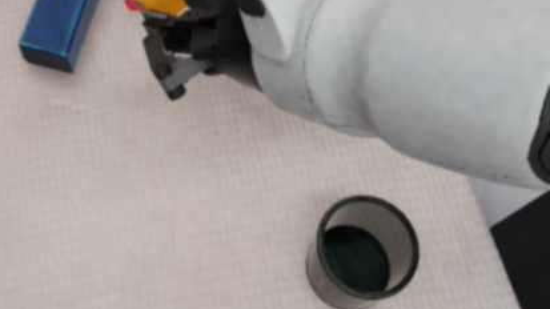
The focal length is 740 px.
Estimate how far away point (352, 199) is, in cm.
64.7
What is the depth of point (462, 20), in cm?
28.7
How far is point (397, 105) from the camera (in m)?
0.307
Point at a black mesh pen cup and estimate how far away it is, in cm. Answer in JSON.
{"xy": [360, 228], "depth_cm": 72.9}
